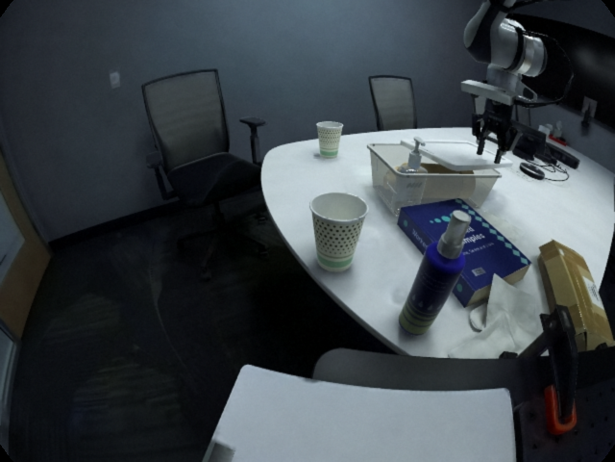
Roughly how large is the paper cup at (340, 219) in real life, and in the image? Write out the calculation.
True span ≈ 12.8 cm
Edges: (336, 191), (348, 267)
Span in pixels = √((348 - 336)² + (267 - 191)²) = 77 px
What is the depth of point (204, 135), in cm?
142.3
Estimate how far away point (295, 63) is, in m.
1.68
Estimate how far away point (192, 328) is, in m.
1.10
